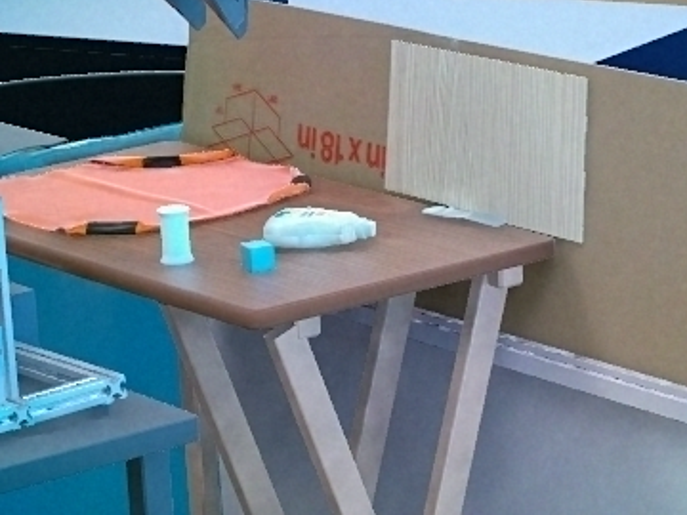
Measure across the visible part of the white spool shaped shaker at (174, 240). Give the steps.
Physical span: about 5.3 cm
Edge pixels: (172, 206), (176, 264)
Span in the image = sqrt((176 - 172)^2 + (264 - 206)^2) = 58 px
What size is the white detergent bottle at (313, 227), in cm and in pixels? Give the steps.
Physical span: about 10.2 cm
Edge pixels: (263, 227), (375, 227)
Span in the image = 375 - 263 = 112 px
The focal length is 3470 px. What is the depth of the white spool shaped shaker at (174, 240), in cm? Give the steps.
Distance from the camera = focal length * physical span / span in the image = 3470 * 5.3 / 58 = 317.1 cm
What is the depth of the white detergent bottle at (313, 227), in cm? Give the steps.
Distance from the camera = focal length * physical span / span in the image = 3470 * 10.2 / 112 = 316.0 cm
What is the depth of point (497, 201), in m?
3.20
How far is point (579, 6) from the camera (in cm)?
446.9
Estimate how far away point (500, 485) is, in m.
3.28
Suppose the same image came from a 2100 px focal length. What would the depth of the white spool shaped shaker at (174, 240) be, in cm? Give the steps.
Distance from the camera = focal length * physical span / span in the image = 2100 * 5.3 / 58 = 191.9 cm
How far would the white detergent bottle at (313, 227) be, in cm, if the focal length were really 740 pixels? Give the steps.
Distance from the camera = focal length * physical span / span in the image = 740 * 10.2 / 112 = 67.4 cm
